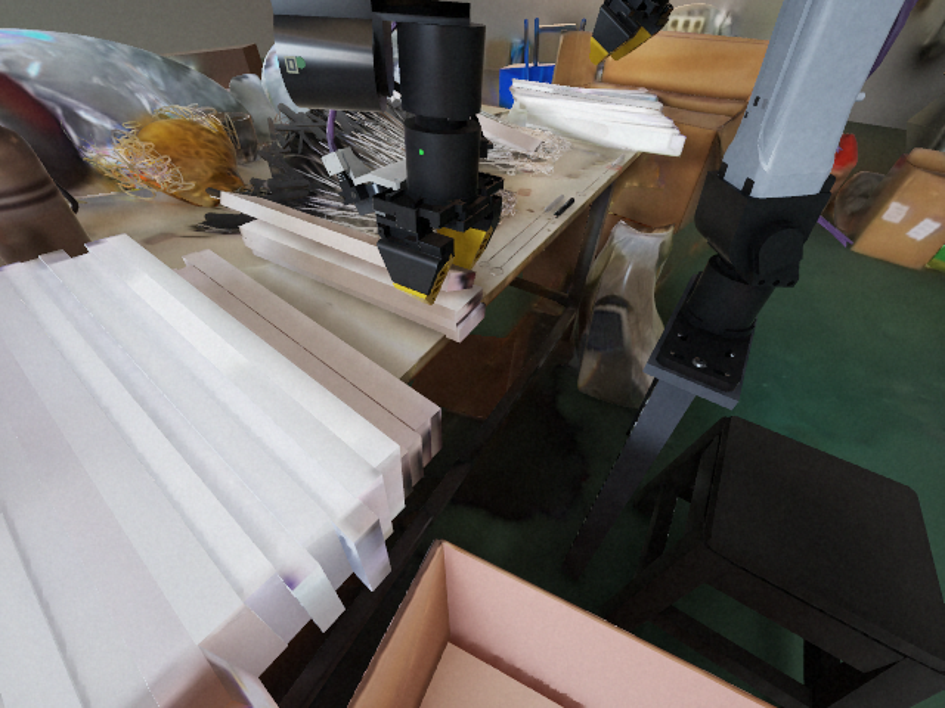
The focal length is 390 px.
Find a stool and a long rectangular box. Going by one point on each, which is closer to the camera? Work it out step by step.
Stool: pixel (812, 580), depth ≈ 49.7 cm
Long rectangular box: pixel (331, 230), depth ≈ 39.2 cm
Depths: 39.2 < 49.7
Answer: long rectangular box
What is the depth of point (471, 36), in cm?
23.8
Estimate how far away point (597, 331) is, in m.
1.107
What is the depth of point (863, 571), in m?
0.508
